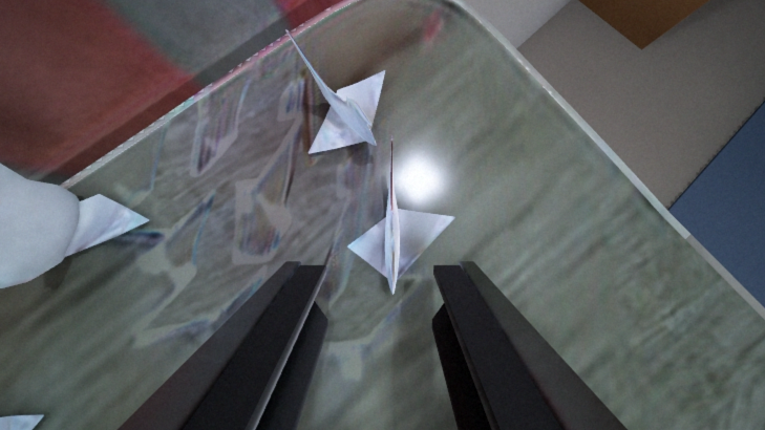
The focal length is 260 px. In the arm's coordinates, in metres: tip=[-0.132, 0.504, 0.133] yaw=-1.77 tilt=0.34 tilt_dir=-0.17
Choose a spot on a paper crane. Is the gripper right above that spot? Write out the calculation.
Paper crane: at (403, 233)
Where the gripper would land: (382, 276)
Offset right in the image ≈ 0.010 m
Offset up in the image ≈ 0.018 m
Image right, in the arm's axes = (cos(yaw), sin(yaw)) = (cos(-1.77), sin(-1.77)) = (-0.198, -0.980)
Image up, in the arm's axes = (-sin(yaw), cos(yaw)) = (0.980, -0.198)
Move = offset right × image right + offset up × image up = 0.010 × (-0.198, -0.980) + 0.018 × (0.980, -0.198) = (0.016, -0.013) m
New position = tip + move = (-0.132, 0.504) + (0.016, -0.013) = (-0.116, 0.491) m
Length of the move = √(0.016² + (-0.013)²) = 0.021 m
Lined up (within 0.02 m)? 0.021 ≥ 0.02, so no
